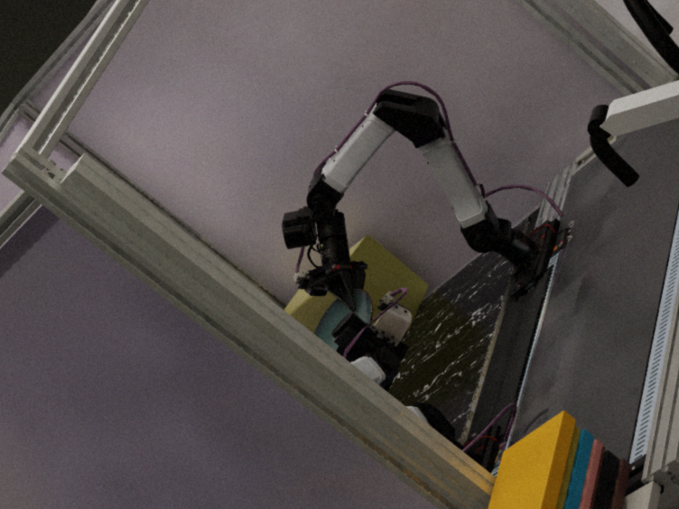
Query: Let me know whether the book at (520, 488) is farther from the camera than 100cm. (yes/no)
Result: yes
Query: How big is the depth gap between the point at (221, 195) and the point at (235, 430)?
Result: approximately 139cm
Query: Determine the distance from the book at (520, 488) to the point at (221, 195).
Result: approximately 172cm
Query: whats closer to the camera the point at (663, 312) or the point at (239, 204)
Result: the point at (663, 312)
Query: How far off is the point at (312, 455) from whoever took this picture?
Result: approximately 291cm
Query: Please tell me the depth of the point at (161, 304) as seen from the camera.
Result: approximately 280cm
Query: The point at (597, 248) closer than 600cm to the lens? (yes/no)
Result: yes
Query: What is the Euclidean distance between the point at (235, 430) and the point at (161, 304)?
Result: approximately 25cm
